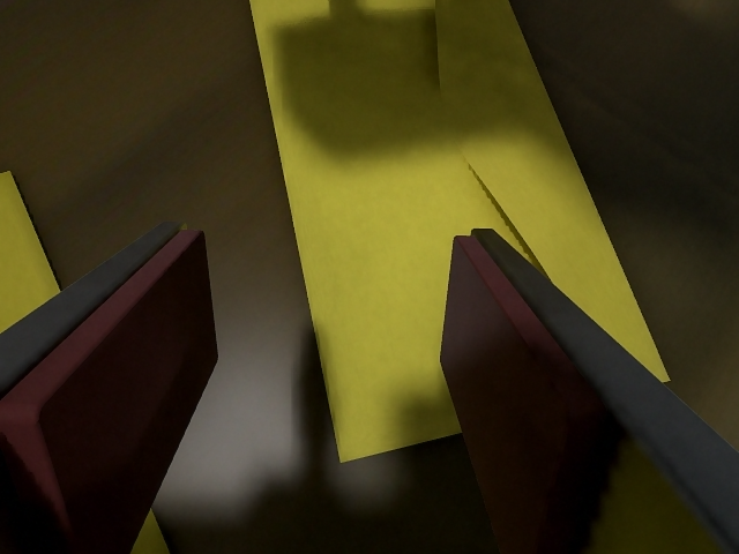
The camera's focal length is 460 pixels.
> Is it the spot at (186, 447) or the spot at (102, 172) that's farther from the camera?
The spot at (102, 172).
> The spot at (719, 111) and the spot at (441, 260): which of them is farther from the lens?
The spot at (719, 111).
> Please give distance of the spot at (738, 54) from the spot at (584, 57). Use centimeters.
About 7.2 cm.
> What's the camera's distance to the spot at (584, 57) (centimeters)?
About 19.9 cm.
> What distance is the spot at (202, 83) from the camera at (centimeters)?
About 18.1 cm.
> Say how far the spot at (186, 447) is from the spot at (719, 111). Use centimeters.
About 24.2 cm.
